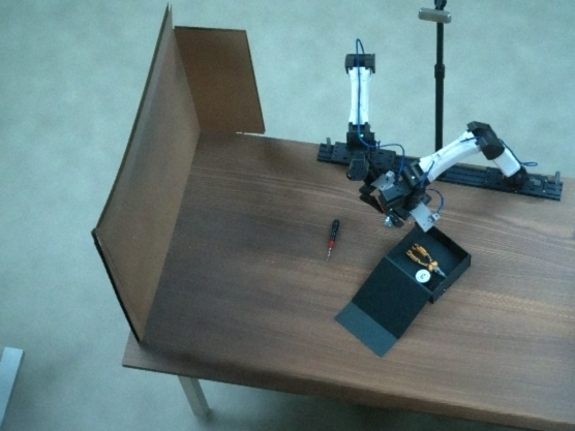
- Width of the black container box at <371, 322> please. Answer in metres. Tell me briefly.
- The black container box at <371, 322> measures 0.20m across.
- What is the longest dimension of the black container box at <371, 322>? Answer in metres. Tell me briefly.
- The physical length of the black container box at <371, 322> comes to roughly 0.43m.
- From this vantage point, how far off is the black container box at <371, 322>? Answer in metres. Tell me briefly.
- The range from the camera to the black container box at <371, 322> is 4.46m.
